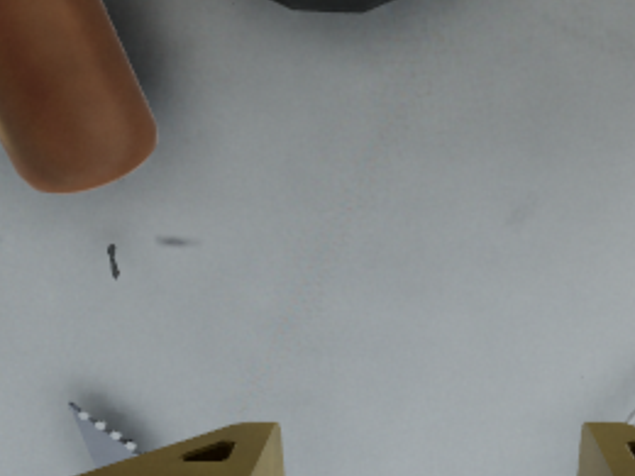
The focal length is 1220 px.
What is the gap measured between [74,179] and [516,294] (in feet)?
0.232

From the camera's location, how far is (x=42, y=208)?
0.633 feet

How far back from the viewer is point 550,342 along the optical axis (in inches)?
7.75

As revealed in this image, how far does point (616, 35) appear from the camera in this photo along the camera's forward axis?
16.9cm

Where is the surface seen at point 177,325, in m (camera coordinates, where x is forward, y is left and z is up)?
(0.202, 0.023, -0.014)

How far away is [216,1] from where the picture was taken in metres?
0.172

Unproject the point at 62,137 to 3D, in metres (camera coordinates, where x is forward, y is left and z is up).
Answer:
(0.166, 0.034, 0.013)

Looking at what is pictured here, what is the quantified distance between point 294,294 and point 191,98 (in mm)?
37

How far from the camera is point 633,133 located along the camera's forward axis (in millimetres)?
176

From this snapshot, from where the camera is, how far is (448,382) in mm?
203

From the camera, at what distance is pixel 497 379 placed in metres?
0.202

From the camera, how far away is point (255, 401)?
0.209 m

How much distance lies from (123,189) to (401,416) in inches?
2.38

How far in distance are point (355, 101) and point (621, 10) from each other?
4.0 centimetres

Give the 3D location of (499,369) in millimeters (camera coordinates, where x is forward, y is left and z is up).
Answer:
(200, -30, -22)

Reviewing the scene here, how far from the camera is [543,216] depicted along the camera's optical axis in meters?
0.185
